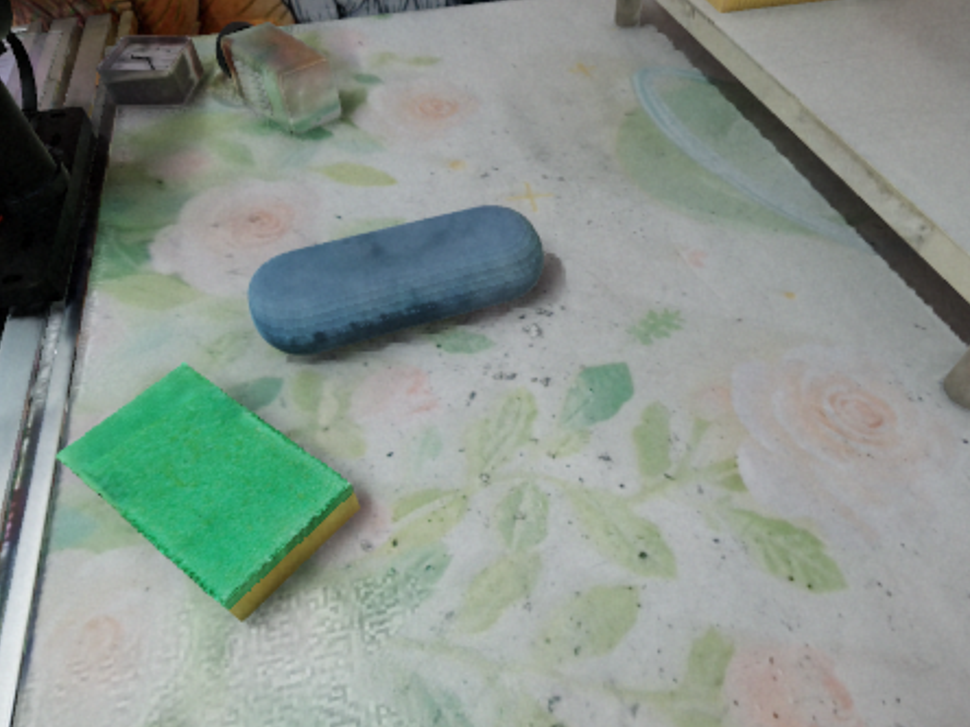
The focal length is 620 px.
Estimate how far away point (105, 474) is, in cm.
26.7
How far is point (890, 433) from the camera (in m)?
0.305
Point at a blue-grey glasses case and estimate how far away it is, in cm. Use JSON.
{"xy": [438, 267], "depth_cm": 32.1}
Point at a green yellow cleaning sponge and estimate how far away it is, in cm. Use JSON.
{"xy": [182, 479], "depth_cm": 26.5}
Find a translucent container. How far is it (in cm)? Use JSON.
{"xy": [254, 60], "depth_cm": 43.3}
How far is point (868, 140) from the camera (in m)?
0.332
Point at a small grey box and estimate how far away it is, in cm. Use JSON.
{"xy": [149, 70], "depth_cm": 46.0}
